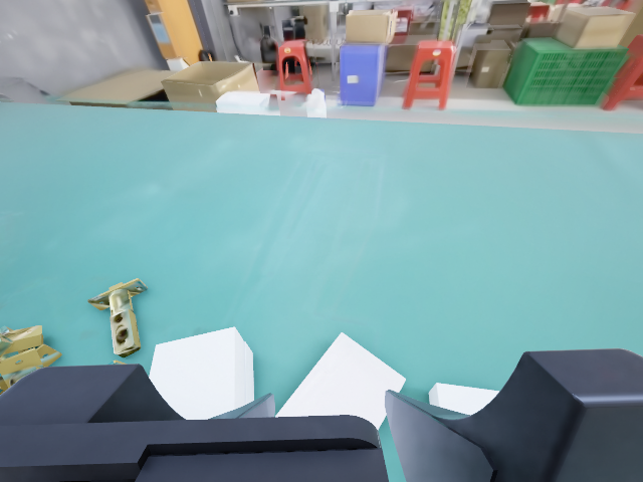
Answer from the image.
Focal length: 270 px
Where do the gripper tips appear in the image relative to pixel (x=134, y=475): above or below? above
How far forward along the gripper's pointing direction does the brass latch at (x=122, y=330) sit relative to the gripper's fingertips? about 14cm
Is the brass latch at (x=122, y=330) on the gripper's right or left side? left
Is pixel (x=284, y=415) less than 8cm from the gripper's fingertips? no
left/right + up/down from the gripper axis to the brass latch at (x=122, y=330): 23cm to the left and 7cm down
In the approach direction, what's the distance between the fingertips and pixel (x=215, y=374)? about 6cm
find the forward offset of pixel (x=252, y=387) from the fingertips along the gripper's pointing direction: about 9cm
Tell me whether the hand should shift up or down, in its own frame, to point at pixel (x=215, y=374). down
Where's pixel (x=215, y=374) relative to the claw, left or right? left
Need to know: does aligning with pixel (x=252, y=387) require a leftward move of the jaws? yes
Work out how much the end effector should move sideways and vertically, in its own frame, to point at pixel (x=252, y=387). 7cm to the left and 10cm down
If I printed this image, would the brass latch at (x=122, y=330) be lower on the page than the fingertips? no
